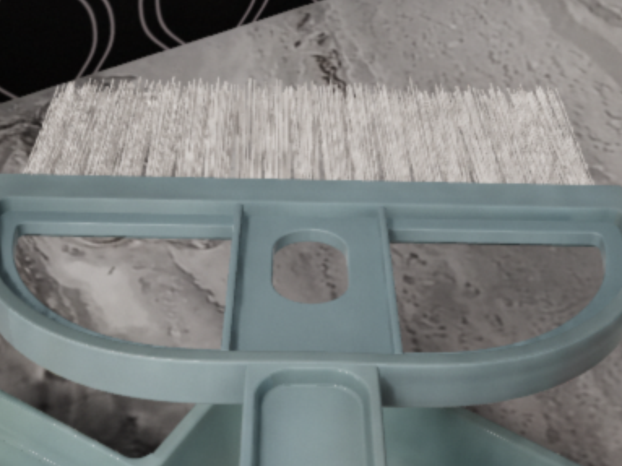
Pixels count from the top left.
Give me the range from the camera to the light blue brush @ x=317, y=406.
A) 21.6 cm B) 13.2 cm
B) 13.2 cm
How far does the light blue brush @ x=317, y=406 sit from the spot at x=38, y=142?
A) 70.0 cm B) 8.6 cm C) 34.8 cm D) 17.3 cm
B) 8.6 cm
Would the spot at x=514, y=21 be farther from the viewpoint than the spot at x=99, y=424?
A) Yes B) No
A) Yes
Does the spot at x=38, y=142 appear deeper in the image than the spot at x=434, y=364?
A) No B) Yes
B) Yes
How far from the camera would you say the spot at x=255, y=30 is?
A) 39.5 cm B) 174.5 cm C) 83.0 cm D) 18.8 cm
A) 39.5 cm
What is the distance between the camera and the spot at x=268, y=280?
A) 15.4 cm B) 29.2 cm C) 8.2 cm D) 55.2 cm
A) 15.4 cm
